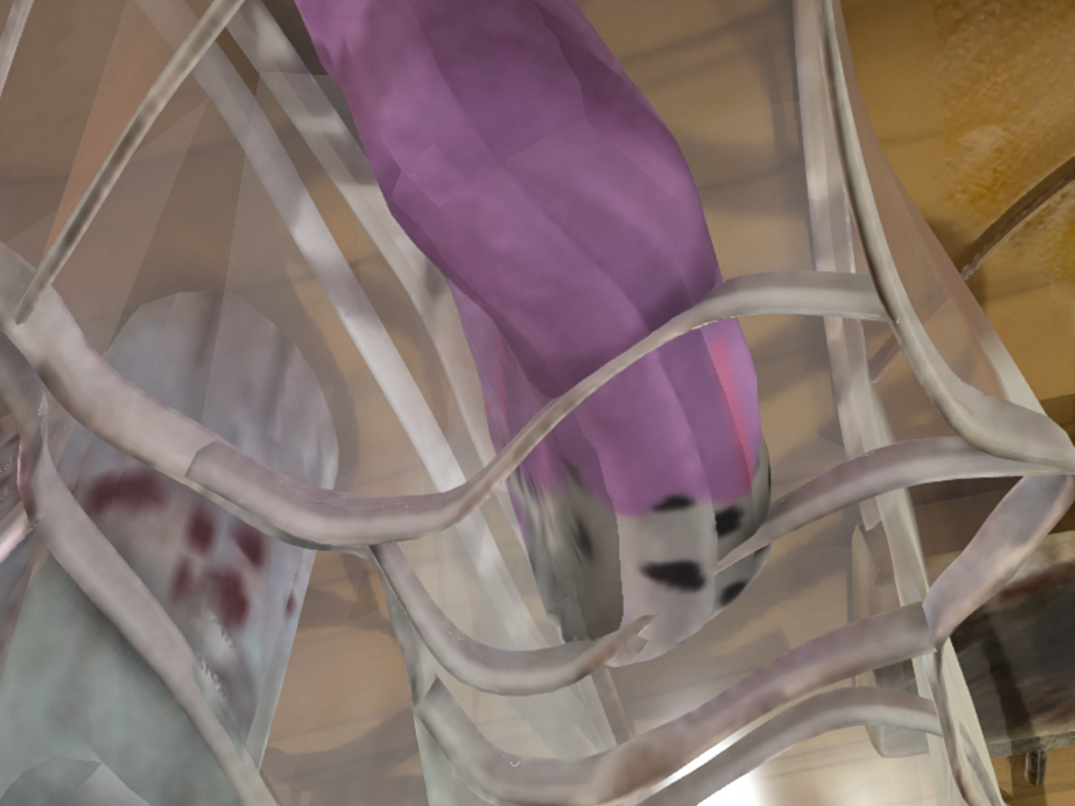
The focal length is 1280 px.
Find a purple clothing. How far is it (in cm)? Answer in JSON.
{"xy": [570, 146], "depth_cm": 12.1}
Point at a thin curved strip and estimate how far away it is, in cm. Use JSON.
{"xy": [1022, 221], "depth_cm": 20.9}
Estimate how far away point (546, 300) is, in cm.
12.7
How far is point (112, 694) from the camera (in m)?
0.168
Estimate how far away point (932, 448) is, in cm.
14.3
